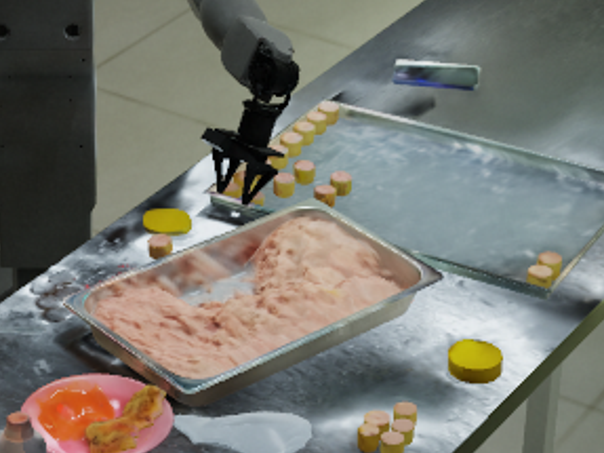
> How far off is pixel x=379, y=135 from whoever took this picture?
4.31m
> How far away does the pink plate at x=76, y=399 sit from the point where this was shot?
3.52m
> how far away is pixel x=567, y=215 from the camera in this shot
4.08m
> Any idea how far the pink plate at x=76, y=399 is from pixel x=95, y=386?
0.04m
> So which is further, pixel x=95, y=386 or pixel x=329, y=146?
pixel x=329, y=146
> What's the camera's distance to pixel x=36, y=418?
3.47m
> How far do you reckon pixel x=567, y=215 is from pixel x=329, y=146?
0.47m
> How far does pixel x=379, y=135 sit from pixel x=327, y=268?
0.55m
